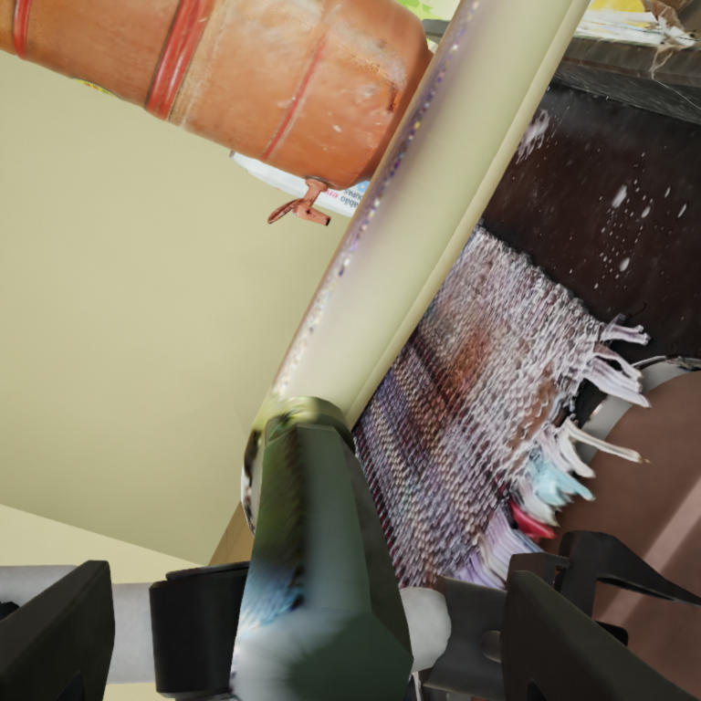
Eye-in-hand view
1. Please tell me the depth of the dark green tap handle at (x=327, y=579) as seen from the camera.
10.1 cm.
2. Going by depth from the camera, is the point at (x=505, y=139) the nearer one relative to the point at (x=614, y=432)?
Yes.
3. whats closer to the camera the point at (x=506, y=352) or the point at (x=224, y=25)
The point at (x=506, y=352).
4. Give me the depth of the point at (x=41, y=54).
77.7 cm.
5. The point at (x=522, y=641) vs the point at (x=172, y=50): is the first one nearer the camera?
Yes.
